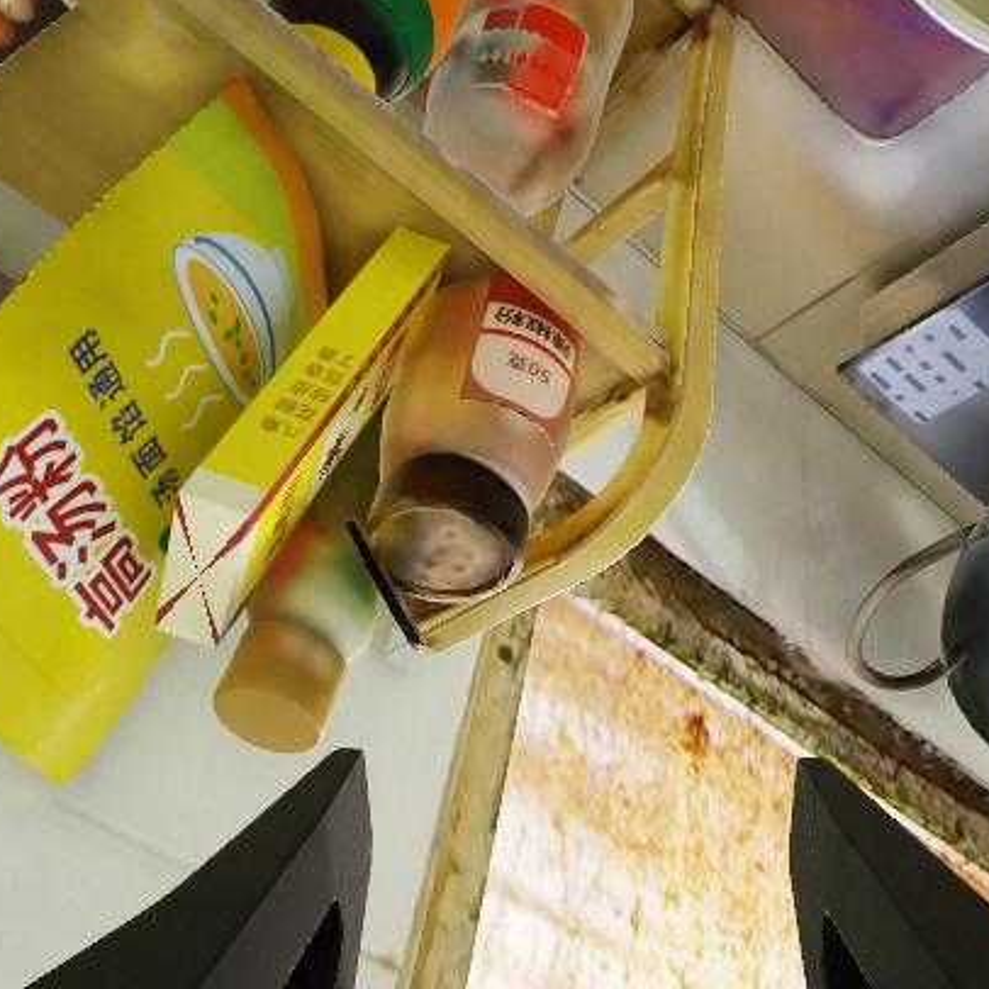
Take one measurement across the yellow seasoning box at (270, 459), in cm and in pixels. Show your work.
Actual size ~ 14.9 cm
Edge pixels: (158, 629), (421, 233)
Apparent size = sqrt((421 - 158)**2 + (629 - 233)**2) = 475 px
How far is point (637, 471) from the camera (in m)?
0.34
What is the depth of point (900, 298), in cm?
64.7
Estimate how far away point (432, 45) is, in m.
0.45
